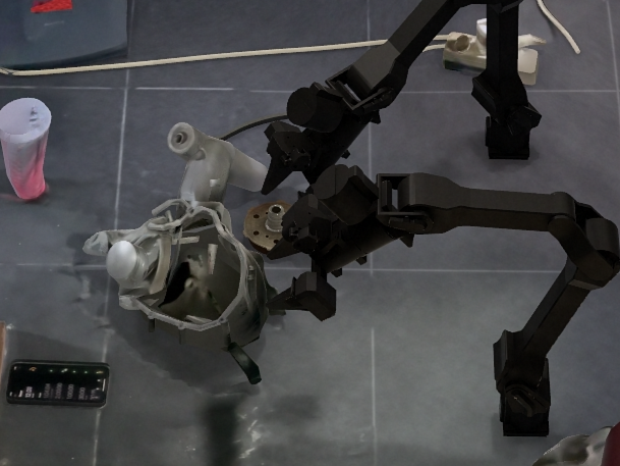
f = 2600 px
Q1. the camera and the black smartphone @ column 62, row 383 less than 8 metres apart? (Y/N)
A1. Y

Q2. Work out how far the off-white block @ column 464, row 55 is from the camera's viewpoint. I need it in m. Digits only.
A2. 4.20

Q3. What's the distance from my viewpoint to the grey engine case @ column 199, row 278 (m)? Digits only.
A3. 3.79

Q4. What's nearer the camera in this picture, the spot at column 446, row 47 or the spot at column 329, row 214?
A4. spot at column 329, row 214

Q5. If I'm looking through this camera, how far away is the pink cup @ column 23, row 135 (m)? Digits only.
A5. 3.89

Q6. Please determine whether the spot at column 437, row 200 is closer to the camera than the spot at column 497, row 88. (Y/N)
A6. Y

